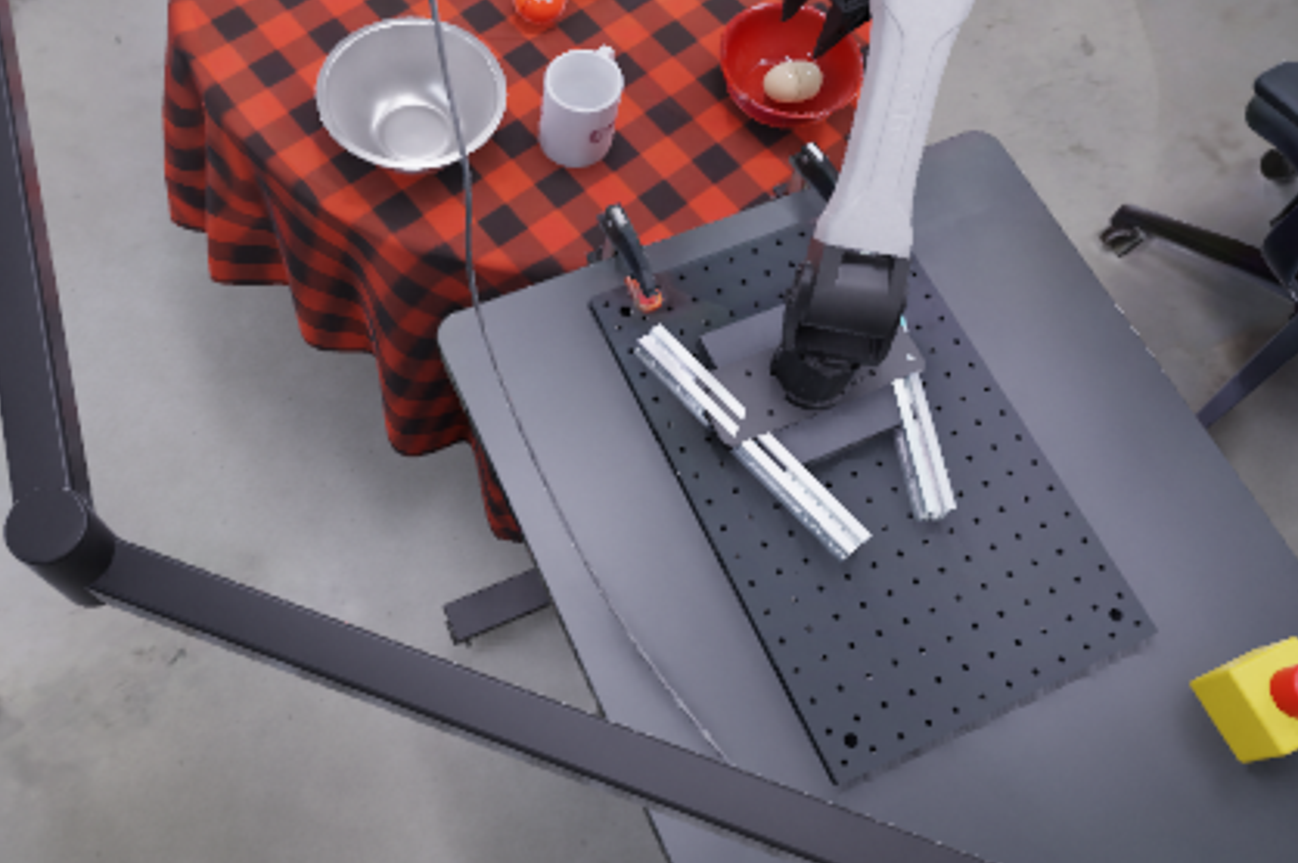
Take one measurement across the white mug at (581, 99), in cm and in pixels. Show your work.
Actual span ≈ 12.2 cm
Endpoints: (573, 166), (588, 49)
Apparent span = √((588 - 573)² + (166 - 49)²) = 118 px
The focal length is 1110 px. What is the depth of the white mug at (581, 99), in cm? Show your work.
Distance from the camera = focal length · actual span / apparent span = 1110 · 12.2 / 118 = 114.8 cm
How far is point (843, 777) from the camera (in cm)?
85.1
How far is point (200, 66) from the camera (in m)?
1.266
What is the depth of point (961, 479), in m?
0.956
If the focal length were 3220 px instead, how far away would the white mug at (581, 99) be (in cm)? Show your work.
Distance from the camera = focal length · actual span / apparent span = 3220 · 12.2 / 118 = 332.9 cm
